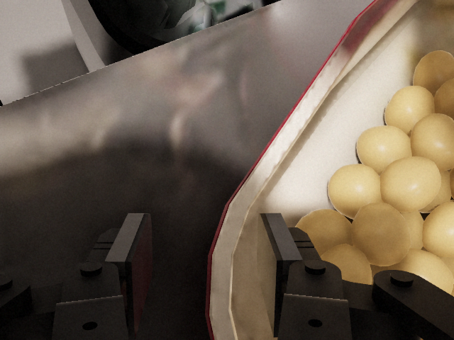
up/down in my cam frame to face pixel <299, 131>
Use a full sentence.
To aim directly at pixel <299, 131>, the end effector must shift, in its own camera frame, up.

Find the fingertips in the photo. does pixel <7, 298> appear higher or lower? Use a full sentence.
Pixel <7, 298> is lower in the photo.

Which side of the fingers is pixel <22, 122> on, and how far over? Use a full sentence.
I need to move sideways to line up with pixel <22, 122>, and the move is 71mm left.

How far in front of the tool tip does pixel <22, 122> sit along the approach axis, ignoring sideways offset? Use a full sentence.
Only counting the approach direction, pixel <22, 122> is forward of the fingertip plane by 52mm.

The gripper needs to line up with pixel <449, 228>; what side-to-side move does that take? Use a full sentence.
The lateral offset of pixel <449, 228> from the gripper fingertips is 96mm right.

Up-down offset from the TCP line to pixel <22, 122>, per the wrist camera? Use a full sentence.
The vertical component of pixel <22, 122>'s offset from the gripper axis, in the wrist image, is 31mm up.

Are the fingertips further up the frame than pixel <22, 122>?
No.

